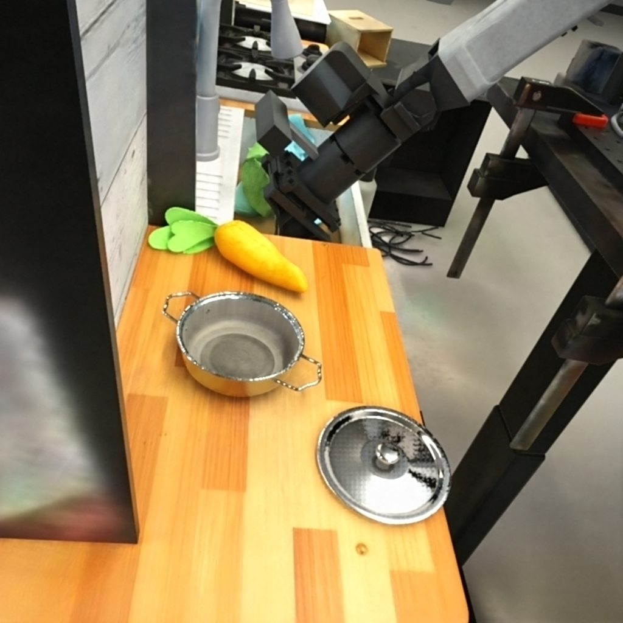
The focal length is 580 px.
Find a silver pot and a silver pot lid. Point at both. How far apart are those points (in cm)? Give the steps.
Silver pot: at (216, 355), depth ≈ 46.3 cm
Silver pot lid: at (374, 477), depth ≈ 40.0 cm
Difference across the image ≈ 14.5 cm
Depth difference = 46.3 - 40.0 = 6.3 cm
Distance = √(difference across the image² + depth difference²) = √(14.5² + 6.3²) = 15.8 cm
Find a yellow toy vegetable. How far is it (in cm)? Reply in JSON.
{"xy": [244, 238], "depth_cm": 53.6}
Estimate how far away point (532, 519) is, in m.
1.087
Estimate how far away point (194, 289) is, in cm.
52.0
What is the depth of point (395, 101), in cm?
56.0
